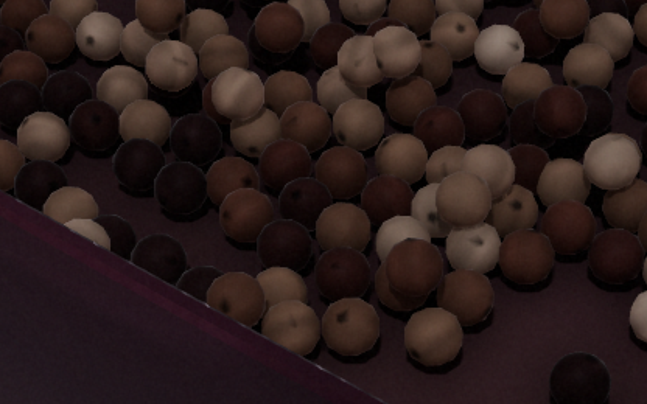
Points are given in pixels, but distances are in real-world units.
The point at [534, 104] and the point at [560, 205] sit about 1.8cm from each other.
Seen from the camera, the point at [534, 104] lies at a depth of 24.4cm.
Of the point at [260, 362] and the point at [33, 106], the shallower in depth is the point at [260, 362].
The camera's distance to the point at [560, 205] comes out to 23.4cm.
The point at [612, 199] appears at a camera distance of 23.6cm.
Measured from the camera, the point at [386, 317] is 23.0cm away.
